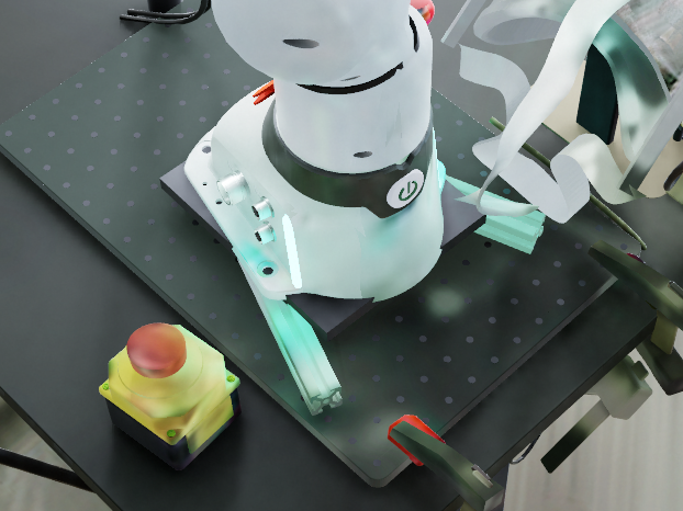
Operator: hey which is further back, the spot at pixel (539, 50) or the stop button located at (190, 395)
Answer in JSON.
Robot: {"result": "spot at pixel (539, 50)"}
Operator: i need the depth for the headset located at (641, 15)
[centimeters] Answer in JSON.
Robot: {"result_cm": 119.9}
Operator: need distance the spot at pixel (201, 362) to the headset located at (641, 15)
[centimeters] Answer in JSON.
Robot: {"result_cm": 40.8}
Operator: What is the true 3D distance from the stop button located at (190, 395) to the spot at pixel (395, 127)? [centimeters] Answer in JSON.
Robot: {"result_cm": 24.3}
